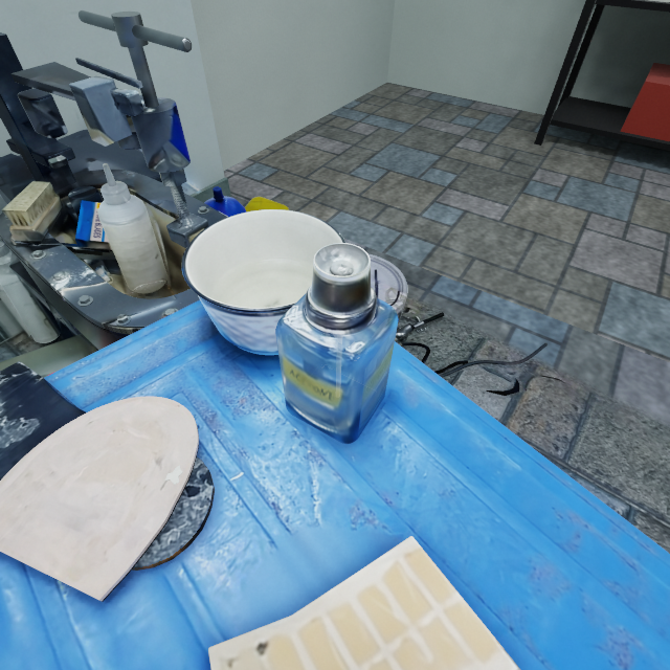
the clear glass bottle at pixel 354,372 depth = 20.6 cm.
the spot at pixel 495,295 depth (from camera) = 110.9 cm.
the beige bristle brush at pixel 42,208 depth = 57.4 cm.
